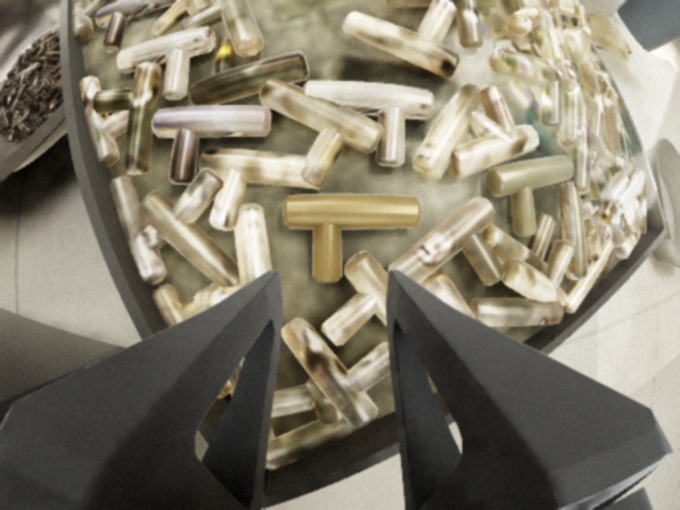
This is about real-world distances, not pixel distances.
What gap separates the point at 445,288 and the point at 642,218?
197 mm

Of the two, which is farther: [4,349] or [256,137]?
[4,349]

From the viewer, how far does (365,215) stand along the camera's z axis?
0.110 m

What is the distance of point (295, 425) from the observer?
0.125m

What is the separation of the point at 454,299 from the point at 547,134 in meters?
0.091

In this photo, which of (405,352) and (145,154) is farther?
(145,154)

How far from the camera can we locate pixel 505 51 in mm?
102

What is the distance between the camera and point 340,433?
0.120 meters

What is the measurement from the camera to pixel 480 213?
115 mm

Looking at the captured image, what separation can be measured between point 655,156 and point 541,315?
74.2cm

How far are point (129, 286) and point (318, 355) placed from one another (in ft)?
0.235

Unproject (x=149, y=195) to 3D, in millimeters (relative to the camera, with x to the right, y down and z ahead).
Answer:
(-69, -21, 103)

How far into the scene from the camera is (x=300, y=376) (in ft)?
0.408

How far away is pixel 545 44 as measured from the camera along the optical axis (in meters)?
0.109

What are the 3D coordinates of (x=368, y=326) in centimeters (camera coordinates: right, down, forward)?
(1.1, 2.8, 12.6)

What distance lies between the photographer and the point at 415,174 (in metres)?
0.121

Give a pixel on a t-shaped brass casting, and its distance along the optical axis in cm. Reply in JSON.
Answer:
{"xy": [389, 213], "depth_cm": 11.0}

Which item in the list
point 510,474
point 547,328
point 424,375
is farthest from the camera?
point 547,328

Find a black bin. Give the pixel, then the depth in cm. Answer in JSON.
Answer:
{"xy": [138, 304], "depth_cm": 9.5}
